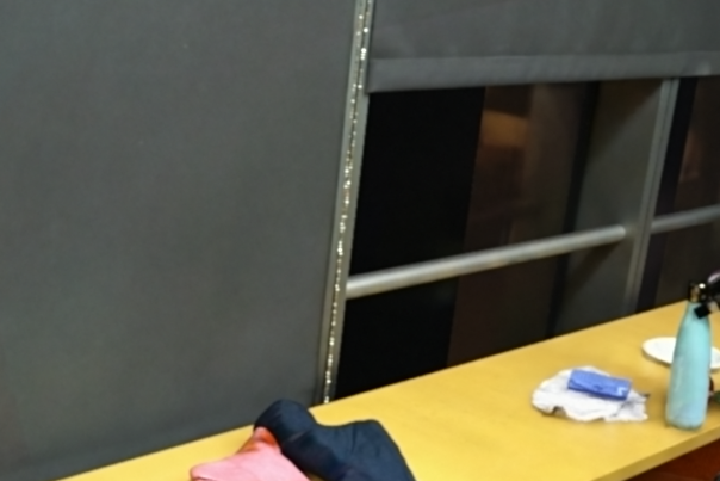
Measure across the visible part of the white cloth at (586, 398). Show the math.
True size ≈ 20.1 cm
Endpoints: (540, 385), (647, 417)
Size in the image = √((647 − 540)² + (417 − 385)²) = 112 px
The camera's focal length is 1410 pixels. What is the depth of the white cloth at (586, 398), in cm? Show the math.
Depth = focal length × true size / size in the image = 1410 × 20.1 / 112 = 253.0 cm
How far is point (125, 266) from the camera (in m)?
2.04
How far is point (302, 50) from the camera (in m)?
2.17
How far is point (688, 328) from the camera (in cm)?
242.0
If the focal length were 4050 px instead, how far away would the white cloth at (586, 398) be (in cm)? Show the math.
Depth = focal length × true size / size in the image = 4050 × 20.1 / 112 = 726.8 cm
